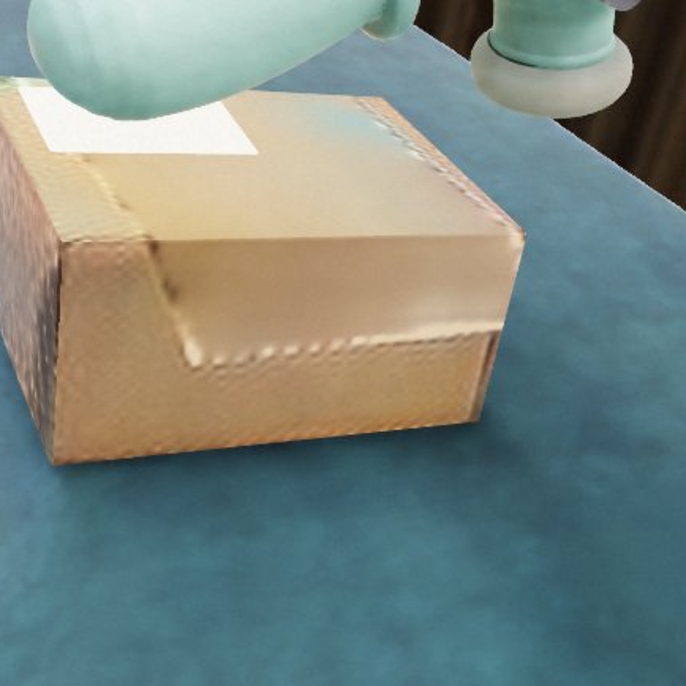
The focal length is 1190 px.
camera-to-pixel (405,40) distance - 24.3 in.
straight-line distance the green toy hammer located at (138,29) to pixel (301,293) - 3.9 in.
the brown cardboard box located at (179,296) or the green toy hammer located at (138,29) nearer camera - The green toy hammer.
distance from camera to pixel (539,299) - 15.7 in.
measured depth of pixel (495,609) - 10.4 in.
